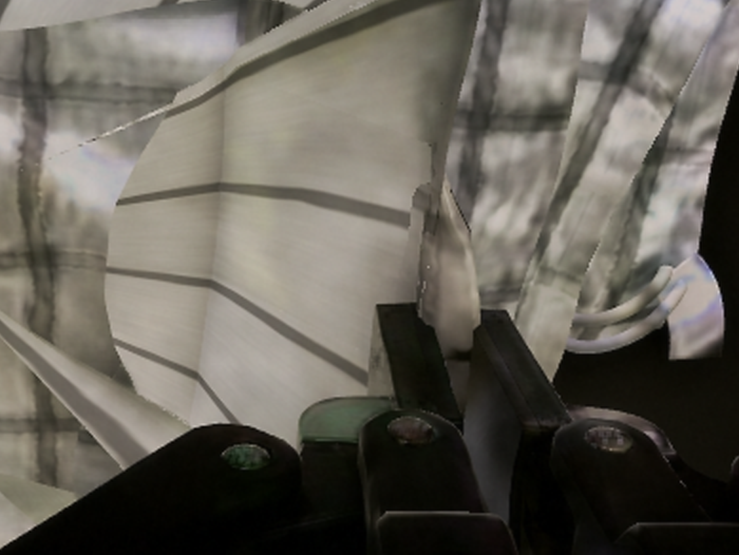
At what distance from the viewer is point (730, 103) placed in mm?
215

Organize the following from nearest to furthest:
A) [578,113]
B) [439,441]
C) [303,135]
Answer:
[439,441] < [303,135] < [578,113]

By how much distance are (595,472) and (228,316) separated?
99mm

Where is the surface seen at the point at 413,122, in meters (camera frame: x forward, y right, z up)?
(0.166, 0.006, 0.022)

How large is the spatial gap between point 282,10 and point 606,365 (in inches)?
4.03

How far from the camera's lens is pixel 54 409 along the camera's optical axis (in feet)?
0.719

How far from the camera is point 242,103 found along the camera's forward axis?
191 millimetres

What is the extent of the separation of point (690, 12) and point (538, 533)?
0.336 feet

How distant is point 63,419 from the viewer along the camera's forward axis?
8.68 inches

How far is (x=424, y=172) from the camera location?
0.168m

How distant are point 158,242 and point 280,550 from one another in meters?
0.098

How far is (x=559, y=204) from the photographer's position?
0.211 meters

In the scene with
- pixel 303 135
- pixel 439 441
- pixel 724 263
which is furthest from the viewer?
pixel 724 263

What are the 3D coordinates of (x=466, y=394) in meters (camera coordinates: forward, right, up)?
(0.161, 0.013, -0.016)

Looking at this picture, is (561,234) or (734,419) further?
(734,419)

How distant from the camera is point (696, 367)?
24.0 centimetres

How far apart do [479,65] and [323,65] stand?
0.033 m

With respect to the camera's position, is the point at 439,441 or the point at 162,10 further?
the point at 162,10

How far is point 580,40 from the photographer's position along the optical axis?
0.646 feet

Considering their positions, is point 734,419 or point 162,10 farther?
point 734,419

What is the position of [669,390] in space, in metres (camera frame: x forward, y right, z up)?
(0.242, 0.062, -0.023)

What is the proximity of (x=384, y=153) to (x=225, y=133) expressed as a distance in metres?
0.037

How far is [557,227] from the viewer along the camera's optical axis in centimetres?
21.3
